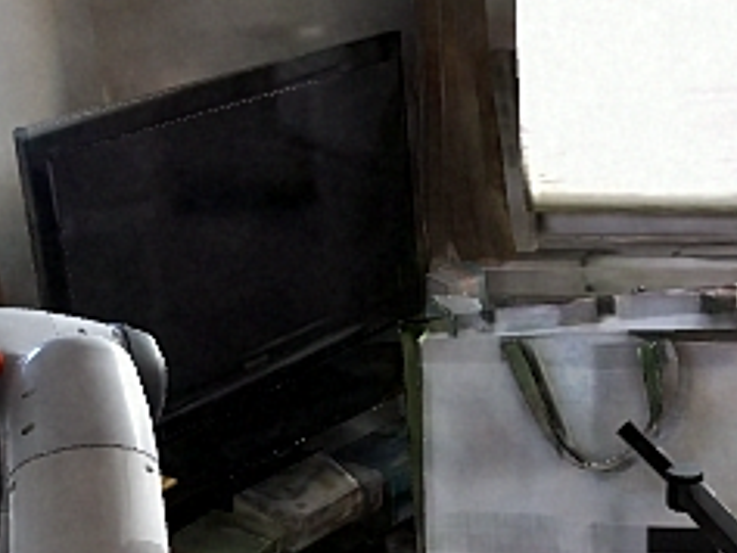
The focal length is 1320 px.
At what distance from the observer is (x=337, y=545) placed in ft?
9.05

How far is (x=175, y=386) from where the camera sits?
2.64 meters

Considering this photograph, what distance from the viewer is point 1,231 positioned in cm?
293.4

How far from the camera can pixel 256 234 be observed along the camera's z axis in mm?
2809

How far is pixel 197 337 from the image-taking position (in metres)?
2.68

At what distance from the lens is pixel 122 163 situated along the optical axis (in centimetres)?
246.3

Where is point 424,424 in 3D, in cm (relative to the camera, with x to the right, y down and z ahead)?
(8.8, 23.8, 216.3)

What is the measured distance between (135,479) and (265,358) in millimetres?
1978

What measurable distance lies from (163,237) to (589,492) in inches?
37.56

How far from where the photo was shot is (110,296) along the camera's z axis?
2.47 meters

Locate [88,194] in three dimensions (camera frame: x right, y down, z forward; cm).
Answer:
(-51.1, -15.4, 239.7)

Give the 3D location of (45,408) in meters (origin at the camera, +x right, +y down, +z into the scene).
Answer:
(-0.227, 0.092, 0.908)

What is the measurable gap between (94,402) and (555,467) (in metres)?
1.34

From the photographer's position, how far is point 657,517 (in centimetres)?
213.2

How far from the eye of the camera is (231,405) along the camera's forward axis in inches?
109.24
